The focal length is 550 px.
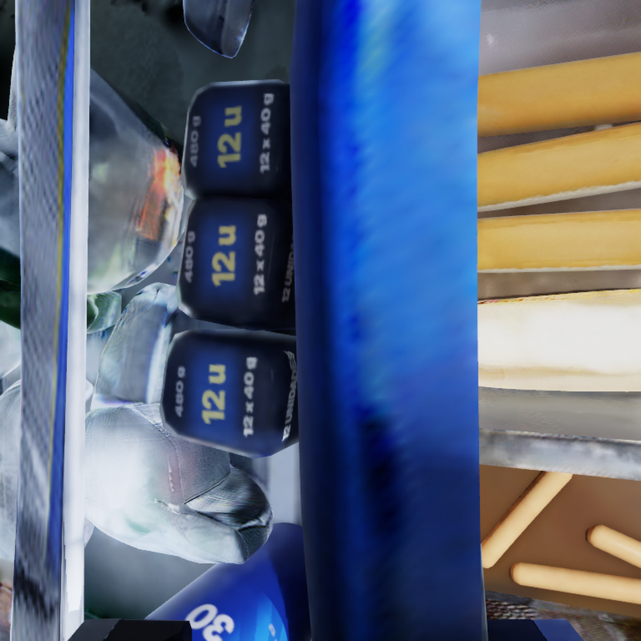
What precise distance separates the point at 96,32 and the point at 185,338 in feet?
4.80

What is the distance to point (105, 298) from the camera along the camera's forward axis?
0.59m

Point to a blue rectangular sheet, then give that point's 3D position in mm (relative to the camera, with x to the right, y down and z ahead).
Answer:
(420,547), at (9, 21, 50)

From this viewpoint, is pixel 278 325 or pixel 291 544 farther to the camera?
pixel 291 544

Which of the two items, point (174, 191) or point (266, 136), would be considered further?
point (174, 191)

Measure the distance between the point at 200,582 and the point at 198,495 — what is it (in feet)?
0.26

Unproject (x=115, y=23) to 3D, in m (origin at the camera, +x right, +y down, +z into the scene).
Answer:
(-0.567, -0.821, 1.521)

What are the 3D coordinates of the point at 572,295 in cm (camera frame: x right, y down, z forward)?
(20.4, -2.1, 44.6)

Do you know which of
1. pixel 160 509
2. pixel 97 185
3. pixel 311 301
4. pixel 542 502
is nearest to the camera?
pixel 311 301

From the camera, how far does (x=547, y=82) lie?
0.44 m

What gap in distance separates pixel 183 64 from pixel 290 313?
1232 millimetres

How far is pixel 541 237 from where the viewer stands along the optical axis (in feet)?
1.44

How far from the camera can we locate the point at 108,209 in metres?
0.51

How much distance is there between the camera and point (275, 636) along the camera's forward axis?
0.41 m

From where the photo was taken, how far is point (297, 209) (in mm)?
62

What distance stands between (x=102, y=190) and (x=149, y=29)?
1.21 meters

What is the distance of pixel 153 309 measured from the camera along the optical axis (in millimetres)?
504

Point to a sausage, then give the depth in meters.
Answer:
[493,543], 0.412 meters

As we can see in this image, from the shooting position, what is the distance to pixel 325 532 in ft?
0.17
